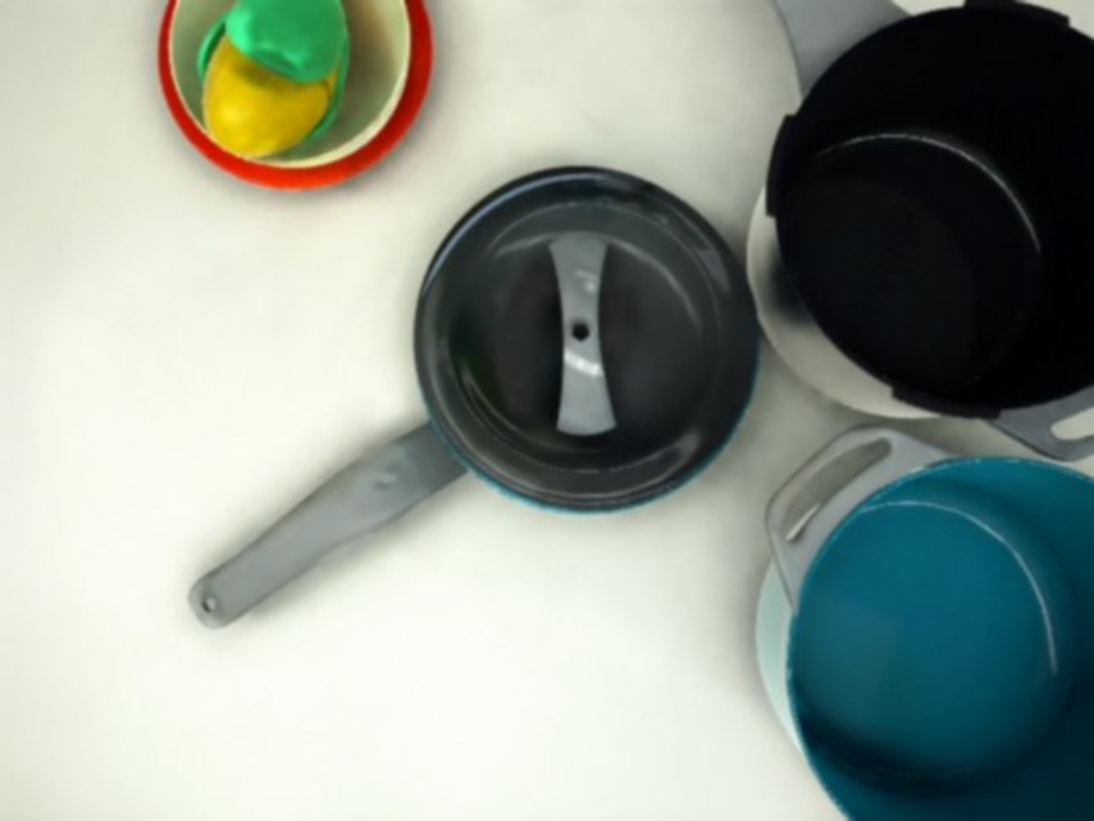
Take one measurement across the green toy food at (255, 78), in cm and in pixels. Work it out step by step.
Actual size ~ 4.7 cm
Edge pixels: (200, 78), (344, 78)
Apparent size = 344 - 200 = 144 px
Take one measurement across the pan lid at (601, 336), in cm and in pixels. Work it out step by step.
Actual size ~ 11.1 cm
Edge pixels: (413, 336), (757, 336)
Apparent size = 757 - 413 = 344 px
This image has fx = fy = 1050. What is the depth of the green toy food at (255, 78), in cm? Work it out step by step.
Depth = focal length * actual size / apparent size = 1050 * 4.7 / 144 = 34.3 cm
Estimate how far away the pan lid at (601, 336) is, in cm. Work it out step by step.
Depth = focal length * actual size / apparent size = 1050 * 11.1 / 344 = 33.9 cm
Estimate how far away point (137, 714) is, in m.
0.37
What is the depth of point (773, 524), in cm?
28.4
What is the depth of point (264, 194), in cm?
38.0
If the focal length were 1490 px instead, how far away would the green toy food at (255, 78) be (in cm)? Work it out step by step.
Depth = focal length * actual size / apparent size = 1490 * 4.7 / 144 = 48.6 cm
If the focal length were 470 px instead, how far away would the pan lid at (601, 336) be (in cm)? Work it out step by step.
Depth = focal length * actual size / apparent size = 470 * 11.1 / 344 = 15.2 cm
